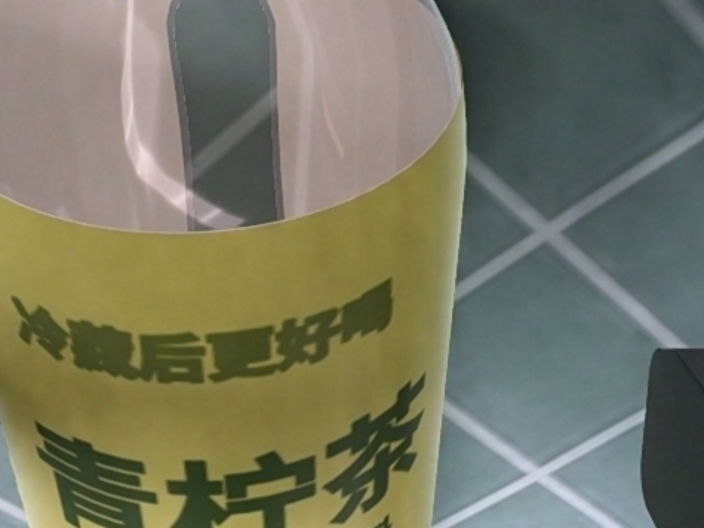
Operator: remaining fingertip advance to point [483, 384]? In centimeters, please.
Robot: 4.8 cm
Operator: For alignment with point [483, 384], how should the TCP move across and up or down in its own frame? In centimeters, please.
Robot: Right: 2.9 cm, then down: 2.0 cm
